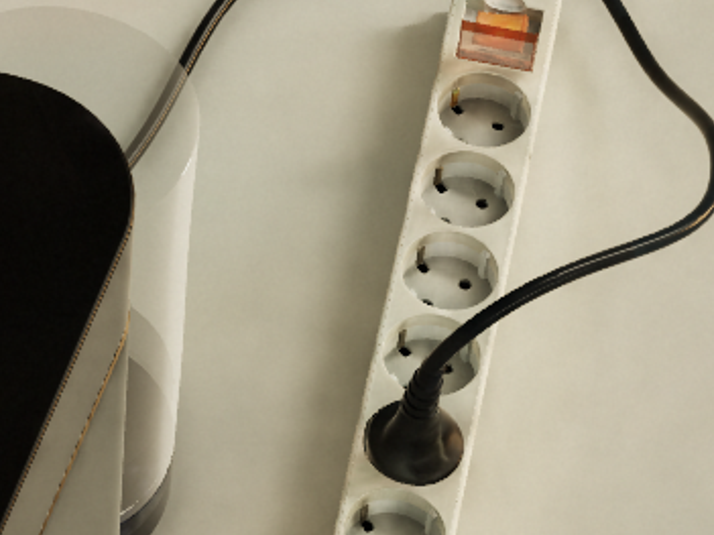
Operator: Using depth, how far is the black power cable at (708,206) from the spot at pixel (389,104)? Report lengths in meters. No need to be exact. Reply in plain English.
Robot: Roughly 0.2 m.
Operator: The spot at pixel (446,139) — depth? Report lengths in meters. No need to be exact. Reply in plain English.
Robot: Depth: 1.7 m.
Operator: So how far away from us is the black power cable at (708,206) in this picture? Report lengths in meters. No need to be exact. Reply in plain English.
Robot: 1.6 m from the camera.
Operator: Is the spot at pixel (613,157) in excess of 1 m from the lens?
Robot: yes
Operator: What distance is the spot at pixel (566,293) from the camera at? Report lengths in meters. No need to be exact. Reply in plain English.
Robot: The camera is 1.7 m from the spot at pixel (566,293).
